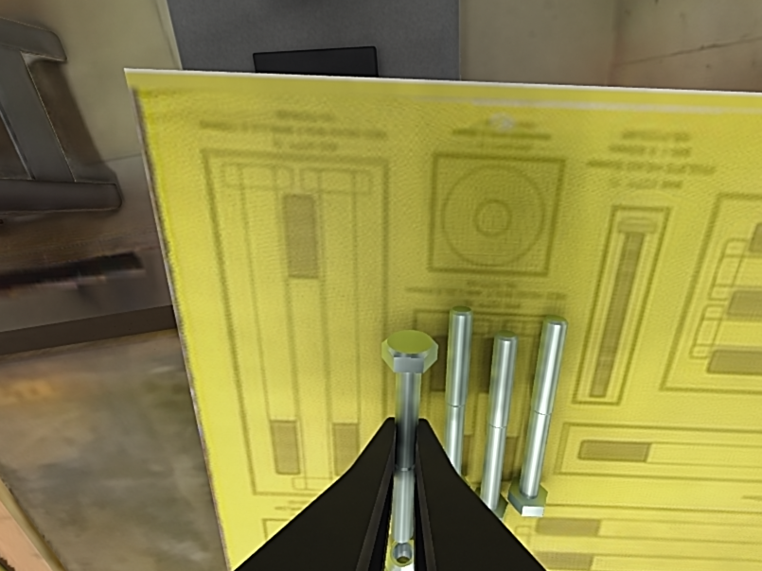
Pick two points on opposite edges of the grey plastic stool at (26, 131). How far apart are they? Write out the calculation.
Real size ~ 37.4 cm
Edge pixels: (22, 23), (30, 214)
Apparent size = sqrt((30 - 22)**2 + (214 - 23)**2) = 191 px
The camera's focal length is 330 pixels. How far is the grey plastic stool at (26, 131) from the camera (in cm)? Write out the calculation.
Distance = focal length * real size / apparent size = 330 * 37.4 / 191 = 64.6 cm
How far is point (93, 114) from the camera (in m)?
0.759
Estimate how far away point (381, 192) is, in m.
0.100
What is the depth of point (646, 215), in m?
0.101
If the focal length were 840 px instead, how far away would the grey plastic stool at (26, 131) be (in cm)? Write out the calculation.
Distance = focal length * real size / apparent size = 840 * 37.4 / 191 = 164.5 cm
